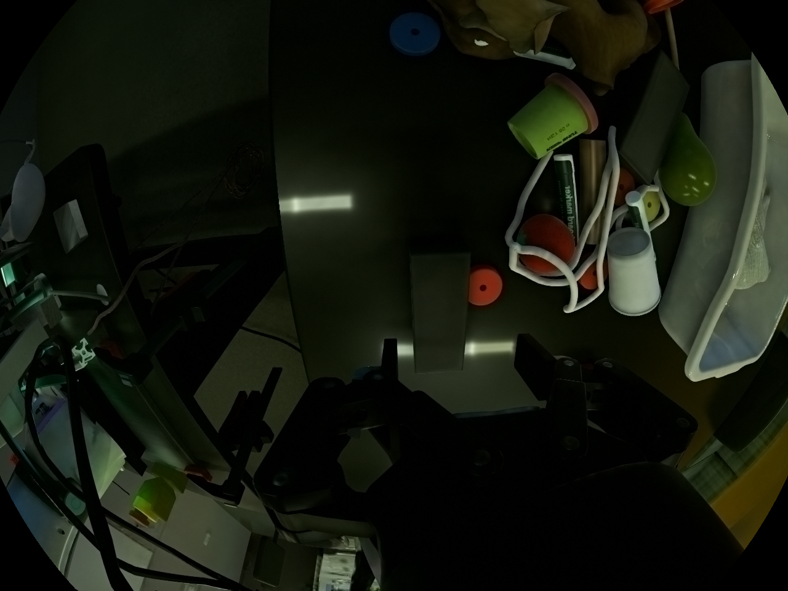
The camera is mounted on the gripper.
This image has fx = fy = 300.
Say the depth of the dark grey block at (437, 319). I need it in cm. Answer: The dark grey block at (437, 319) sits about 24.8 cm away.
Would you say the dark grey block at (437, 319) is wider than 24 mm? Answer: Yes.
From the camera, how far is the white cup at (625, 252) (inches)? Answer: The depth is 7.9 in.
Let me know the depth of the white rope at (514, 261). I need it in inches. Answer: Estimated at 8.3 in.
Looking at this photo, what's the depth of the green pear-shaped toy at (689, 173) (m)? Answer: Looks like 0.148 m.
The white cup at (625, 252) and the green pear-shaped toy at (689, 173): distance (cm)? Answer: Roughly 9.9 cm in a straight line.
